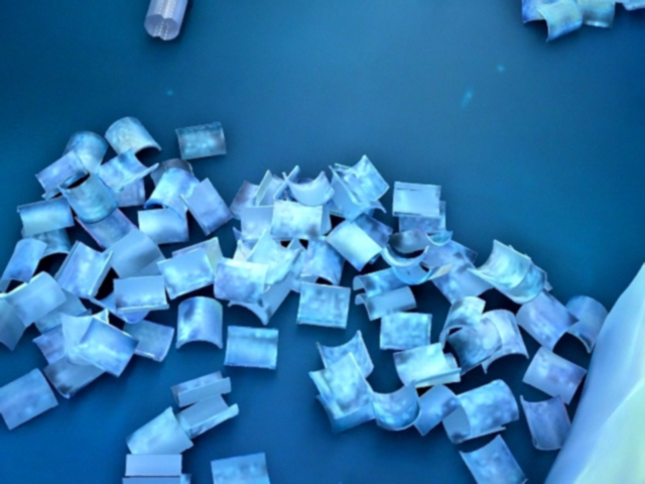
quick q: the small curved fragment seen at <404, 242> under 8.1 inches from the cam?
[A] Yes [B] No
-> B
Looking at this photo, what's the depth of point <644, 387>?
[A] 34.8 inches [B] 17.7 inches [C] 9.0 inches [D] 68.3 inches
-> C
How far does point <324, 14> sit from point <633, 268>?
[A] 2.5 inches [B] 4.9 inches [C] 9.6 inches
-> B
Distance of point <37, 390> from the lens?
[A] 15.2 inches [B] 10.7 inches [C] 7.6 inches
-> B
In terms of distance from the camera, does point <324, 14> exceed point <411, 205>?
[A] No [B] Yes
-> B
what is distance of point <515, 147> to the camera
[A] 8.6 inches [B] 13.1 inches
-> B
